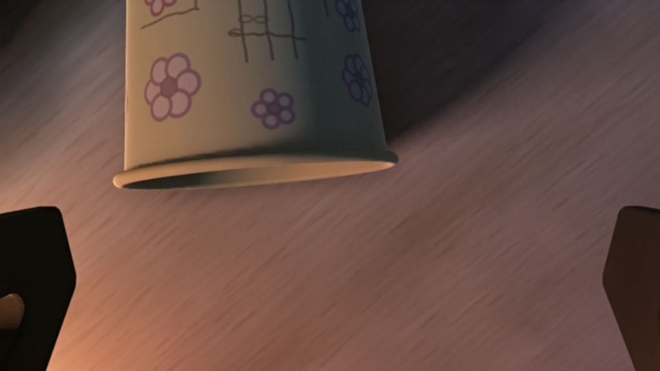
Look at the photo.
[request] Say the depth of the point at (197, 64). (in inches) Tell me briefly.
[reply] Along the camera's viewing axis, the point at (197, 64) is 4.7in out.
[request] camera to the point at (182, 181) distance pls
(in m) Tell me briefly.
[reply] In this image, the depth of the point at (182, 181) is roughly 0.170m.
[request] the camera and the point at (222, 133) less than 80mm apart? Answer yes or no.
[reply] No.
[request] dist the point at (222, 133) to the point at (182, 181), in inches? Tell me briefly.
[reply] The direct distance between the point at (222, 133) and the point at (182, 181) works out to 2.3in.
